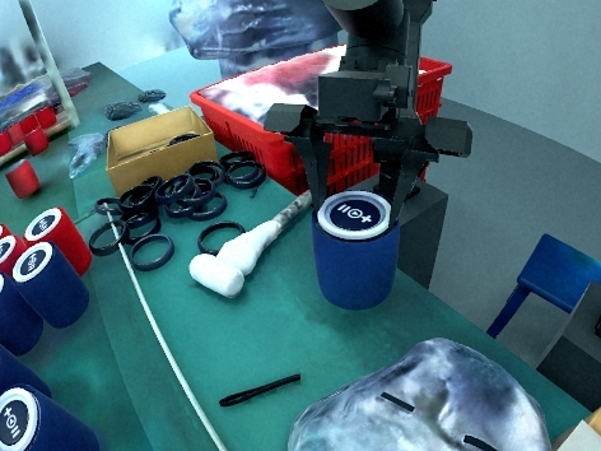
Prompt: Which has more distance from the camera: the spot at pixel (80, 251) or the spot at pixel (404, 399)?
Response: spot at pixel (80, 251)

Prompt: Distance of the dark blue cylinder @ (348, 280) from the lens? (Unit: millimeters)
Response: 329

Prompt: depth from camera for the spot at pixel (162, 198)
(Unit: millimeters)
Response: 595

